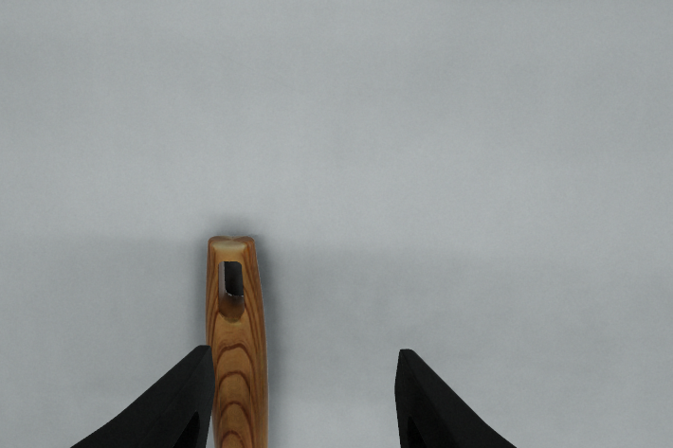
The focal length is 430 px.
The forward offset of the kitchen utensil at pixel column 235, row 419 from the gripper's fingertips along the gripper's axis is 0.035 metres.
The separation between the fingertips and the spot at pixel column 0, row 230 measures 0.126 metres.
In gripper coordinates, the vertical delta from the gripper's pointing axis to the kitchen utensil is 0.064 metres down.
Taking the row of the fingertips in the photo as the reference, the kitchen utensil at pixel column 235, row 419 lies below it.
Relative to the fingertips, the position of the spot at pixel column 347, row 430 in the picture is lower.
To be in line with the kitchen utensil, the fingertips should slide 0.028 metres left.
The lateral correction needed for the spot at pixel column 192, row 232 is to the left.
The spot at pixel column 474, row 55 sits 0.128 metres from the camera.
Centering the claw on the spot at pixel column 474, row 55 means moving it 0.049 metres right and 0.066 metres up.
